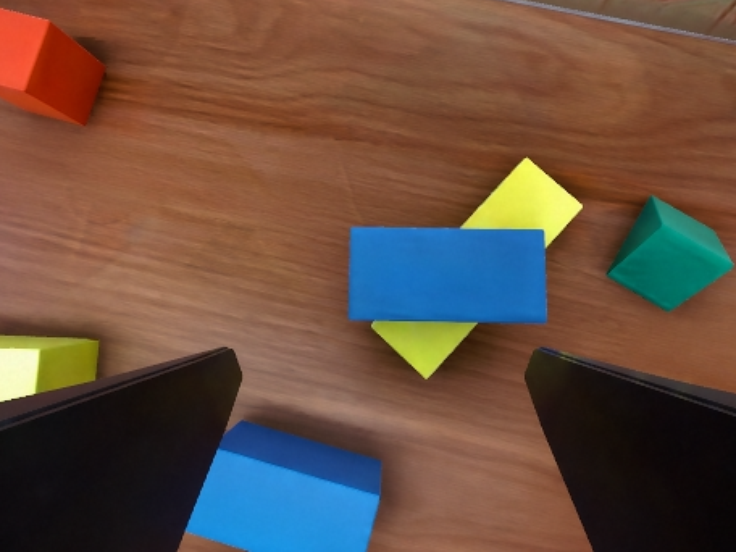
- the blue arch block seen at (472, 278) longest dimension (m): 0.060
- gripper opening for the blue arch block seen at (472, 278) (m): 0.029
- spatial distance the green triangular block seen at (678, 259) to the red cube seen at (42, 81) (m): 0.251
